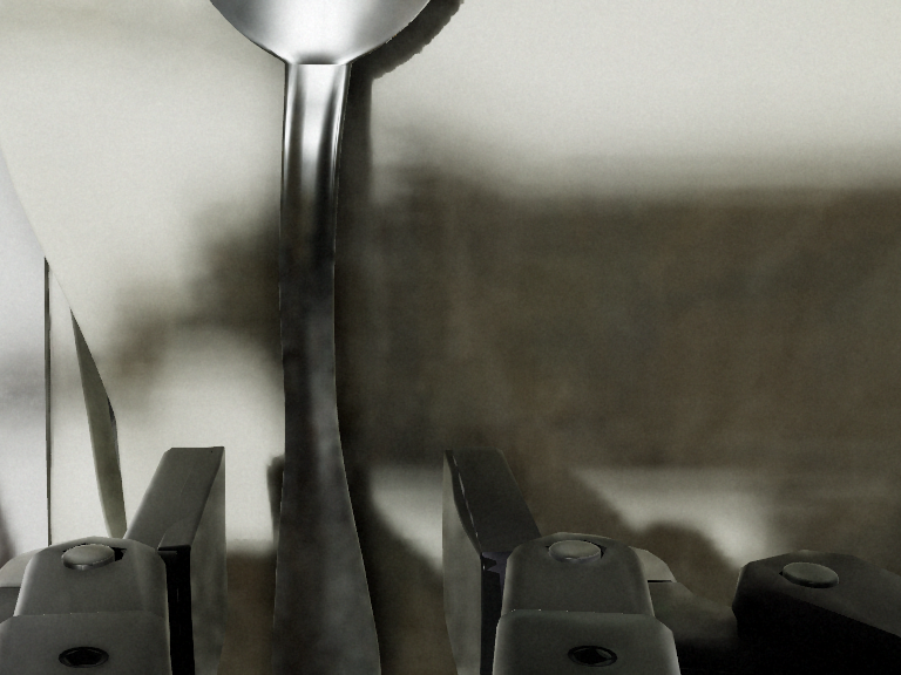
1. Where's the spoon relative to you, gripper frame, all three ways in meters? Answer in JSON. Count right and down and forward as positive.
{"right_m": -0.002, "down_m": 0.023, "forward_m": 0.026}
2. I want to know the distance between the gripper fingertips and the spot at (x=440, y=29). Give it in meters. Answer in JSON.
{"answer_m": 0.061}
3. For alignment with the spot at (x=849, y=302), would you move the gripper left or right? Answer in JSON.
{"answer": "right"}
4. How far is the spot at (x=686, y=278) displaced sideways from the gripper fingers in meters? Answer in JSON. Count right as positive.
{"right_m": 0.044}
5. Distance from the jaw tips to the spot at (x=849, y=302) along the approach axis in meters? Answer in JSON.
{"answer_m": 0.009}
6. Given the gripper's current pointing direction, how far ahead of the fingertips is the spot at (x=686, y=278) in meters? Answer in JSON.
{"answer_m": 0.012}
